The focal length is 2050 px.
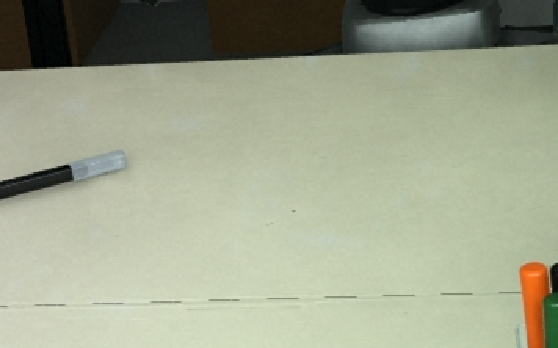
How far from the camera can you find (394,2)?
5.616 feet

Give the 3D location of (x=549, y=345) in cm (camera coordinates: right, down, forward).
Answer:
(11.4, 7.2, 86.6)

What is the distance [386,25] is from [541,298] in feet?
2.806

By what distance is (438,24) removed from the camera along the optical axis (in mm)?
1702

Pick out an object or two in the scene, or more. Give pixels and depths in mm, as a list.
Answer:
- black marker (65, 173): 1386 mm

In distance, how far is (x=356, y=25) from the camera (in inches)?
67.62

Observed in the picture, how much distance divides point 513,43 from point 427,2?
0.089 meters

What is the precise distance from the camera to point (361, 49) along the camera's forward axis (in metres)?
1.719

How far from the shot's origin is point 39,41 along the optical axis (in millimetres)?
2450

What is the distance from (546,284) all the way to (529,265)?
11mm

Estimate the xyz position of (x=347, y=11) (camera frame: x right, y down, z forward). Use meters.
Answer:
(0.058, -0.138, 1.744)

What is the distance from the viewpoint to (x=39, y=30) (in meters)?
2.452

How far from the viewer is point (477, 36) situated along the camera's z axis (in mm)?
1703

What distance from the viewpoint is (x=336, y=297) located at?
119.6cm
